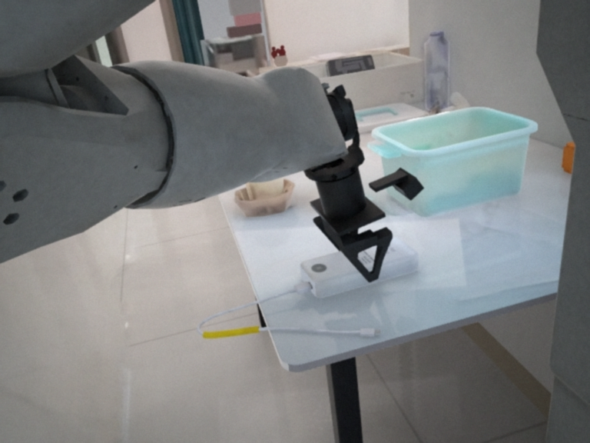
| sensor-to-teal plastic bin near (478, 146) distance | 82.2 cm |
| depth at the translucent water bottle near (432, 51) | 136.5 cm |
| nearer the camera, the charging cable near (236, 331) or the brown cup holder near (279, 205) | the charging cable |
| pixel (367, 124) range from camera | 134.6 cm |
